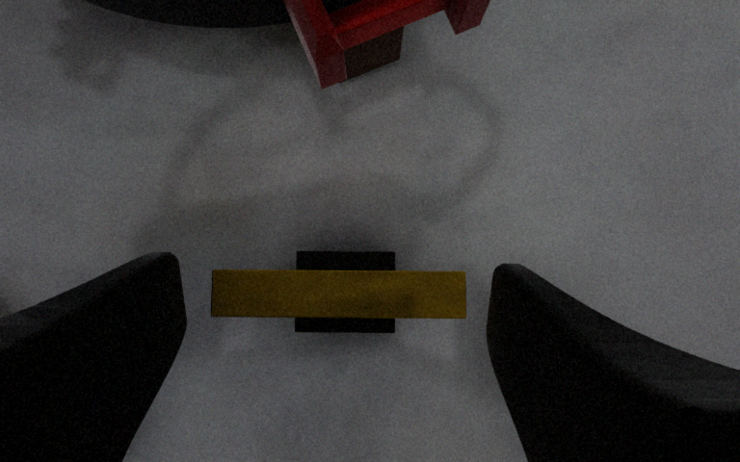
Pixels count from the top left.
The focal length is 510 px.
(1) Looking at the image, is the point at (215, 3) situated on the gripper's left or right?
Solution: left
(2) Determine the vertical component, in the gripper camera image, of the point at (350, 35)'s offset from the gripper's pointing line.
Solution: up: 2.2 inches
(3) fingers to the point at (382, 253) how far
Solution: 0.9 inches
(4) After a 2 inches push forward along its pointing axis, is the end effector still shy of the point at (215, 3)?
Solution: no
